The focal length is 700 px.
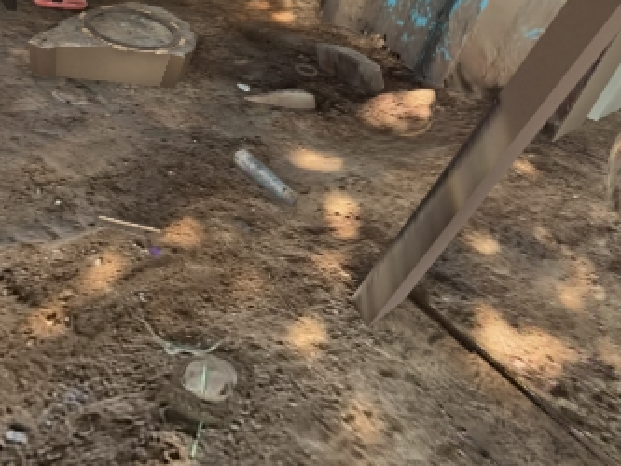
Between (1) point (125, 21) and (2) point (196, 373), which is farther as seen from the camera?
(1) point (125, 21)

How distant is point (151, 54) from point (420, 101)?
361mm

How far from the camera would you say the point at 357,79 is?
98.1 centimetres

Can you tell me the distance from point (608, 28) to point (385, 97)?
0.530 m

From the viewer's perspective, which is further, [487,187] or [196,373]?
[487,187]

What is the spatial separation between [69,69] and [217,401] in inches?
19.05

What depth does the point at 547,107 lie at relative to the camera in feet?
1.533

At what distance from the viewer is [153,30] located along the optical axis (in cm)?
84.5

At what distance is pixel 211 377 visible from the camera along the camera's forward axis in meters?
0.471

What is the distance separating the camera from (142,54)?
80.0 centimetres

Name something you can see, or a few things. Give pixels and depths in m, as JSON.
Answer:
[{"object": "small grey stone", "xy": [209, 377], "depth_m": 0.471}, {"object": "tan speckled stone", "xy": [418, 116], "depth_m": 0.916}, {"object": "brown post", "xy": [575, 28], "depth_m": 0.432}, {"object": "grey flat stone slab", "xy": [168, 69], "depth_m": 0.821}]

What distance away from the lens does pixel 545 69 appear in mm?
447

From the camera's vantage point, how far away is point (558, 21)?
1.453 feet

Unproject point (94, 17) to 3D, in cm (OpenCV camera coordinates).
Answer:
(-25.6, -25.2, 82.9)

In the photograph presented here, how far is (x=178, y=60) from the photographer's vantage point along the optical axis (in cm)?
81.5

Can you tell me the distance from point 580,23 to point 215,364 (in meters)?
0.316

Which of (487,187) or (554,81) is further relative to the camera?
(487,187)

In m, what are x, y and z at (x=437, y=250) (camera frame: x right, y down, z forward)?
(0.099, 0.015, 0.555)
